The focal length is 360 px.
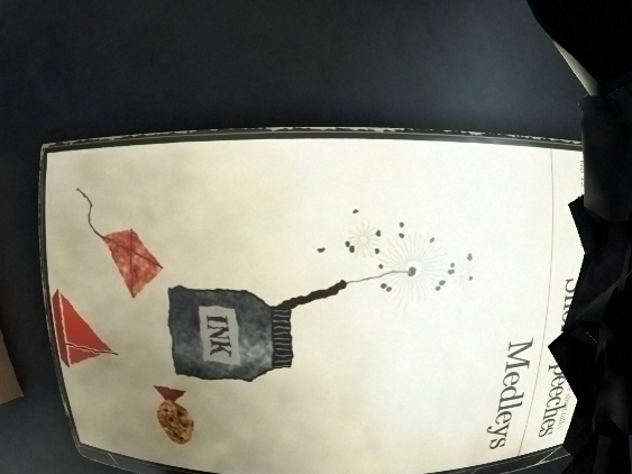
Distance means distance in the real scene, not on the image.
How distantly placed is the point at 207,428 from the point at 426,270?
0.073 m

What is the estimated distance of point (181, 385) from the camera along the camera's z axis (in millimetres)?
88

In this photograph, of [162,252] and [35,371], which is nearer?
[162,252]

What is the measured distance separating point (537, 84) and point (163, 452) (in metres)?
0.166

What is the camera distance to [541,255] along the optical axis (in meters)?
0.083

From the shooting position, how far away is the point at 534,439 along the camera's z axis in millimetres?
88

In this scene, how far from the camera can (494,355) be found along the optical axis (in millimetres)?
86

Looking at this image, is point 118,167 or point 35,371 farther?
point 35,371

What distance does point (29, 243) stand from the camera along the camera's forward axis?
0.103 m

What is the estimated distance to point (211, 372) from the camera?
0.286 feet

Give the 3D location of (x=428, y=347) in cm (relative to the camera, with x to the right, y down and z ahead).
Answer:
(2.8, 2.8, 8.6)

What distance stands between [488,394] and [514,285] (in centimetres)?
3.2

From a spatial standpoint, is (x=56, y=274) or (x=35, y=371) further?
(x=35, y=371)

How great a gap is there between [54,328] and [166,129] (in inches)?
2.78

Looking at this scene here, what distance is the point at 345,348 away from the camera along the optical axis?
0.282 feet

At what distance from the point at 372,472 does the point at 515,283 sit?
67 mm

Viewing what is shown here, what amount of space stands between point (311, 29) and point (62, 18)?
9.9 centimetres

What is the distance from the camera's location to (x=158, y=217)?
0.084m

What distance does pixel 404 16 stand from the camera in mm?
95

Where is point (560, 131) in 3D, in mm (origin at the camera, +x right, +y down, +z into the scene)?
(82, -33, 97)

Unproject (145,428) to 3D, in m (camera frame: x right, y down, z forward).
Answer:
(-0.050, 0.058, 0.089)
